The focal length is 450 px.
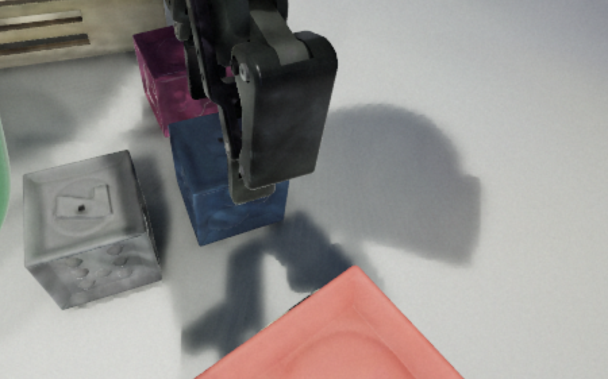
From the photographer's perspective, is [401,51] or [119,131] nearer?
[119,131]

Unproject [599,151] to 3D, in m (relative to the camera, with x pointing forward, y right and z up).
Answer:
(0.348, 0.212, 0.028)

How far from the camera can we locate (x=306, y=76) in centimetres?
13.0

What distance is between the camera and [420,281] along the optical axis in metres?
0.269

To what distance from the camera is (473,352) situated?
24.7cm

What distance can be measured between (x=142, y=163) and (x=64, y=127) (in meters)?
0.069

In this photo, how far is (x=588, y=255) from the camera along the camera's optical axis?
29.2 cm

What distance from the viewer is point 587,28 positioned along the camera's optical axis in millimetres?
449

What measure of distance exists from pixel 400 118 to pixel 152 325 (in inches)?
8.99

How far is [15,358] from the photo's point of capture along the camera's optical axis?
0.217 meters

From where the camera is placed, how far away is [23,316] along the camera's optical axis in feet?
0.753

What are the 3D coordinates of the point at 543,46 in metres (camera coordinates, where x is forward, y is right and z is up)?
(0.425, 0.216, 0.130)

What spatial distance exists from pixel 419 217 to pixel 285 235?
0.283 ft

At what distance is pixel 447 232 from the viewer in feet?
0.954

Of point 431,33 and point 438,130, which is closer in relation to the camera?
point 438,130

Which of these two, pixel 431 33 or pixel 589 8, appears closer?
pixel 431 33

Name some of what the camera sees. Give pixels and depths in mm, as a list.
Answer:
- grey block (92, 240): 204 mm
